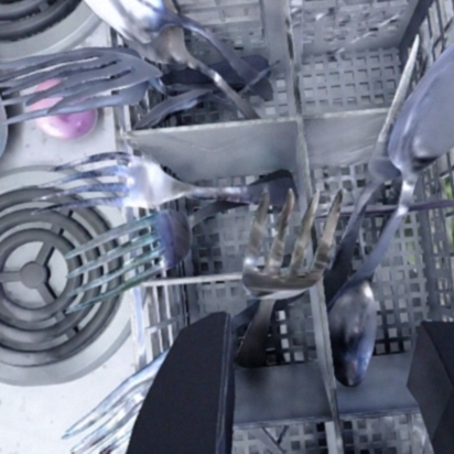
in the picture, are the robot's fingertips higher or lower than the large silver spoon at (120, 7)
Lower.
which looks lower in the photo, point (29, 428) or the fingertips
Point (29, 428).
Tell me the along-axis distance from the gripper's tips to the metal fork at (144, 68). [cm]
Approx. 9.9 centimetres.
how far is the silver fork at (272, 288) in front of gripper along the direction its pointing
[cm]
Approx. 7.2 centimetres.
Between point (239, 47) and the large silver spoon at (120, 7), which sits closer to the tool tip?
The large silver spoon at (120, 7).
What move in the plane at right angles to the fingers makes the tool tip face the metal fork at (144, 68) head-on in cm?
Left by 5.8 centimetres, up by 4.1 centimetres.
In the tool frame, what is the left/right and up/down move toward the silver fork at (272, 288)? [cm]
Left by 1.3 centimetres, down by 3.5 centimetres.
